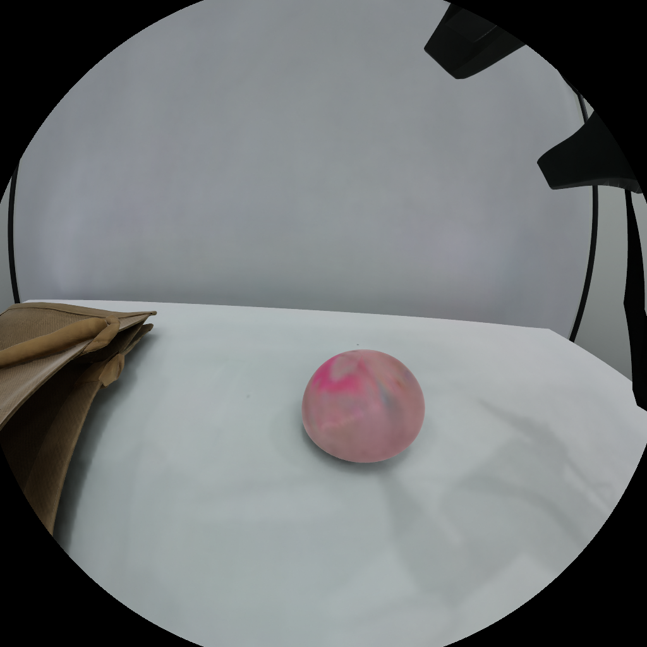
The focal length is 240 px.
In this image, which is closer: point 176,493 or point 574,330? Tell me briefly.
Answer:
Point 176,493 sits closer.
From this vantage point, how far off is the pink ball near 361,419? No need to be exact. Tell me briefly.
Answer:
Depth: 9 cm.
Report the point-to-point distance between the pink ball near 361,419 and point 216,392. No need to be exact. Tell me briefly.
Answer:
Around 11 cm, point to point.
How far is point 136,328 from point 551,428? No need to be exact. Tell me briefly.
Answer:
I get 37 cm.
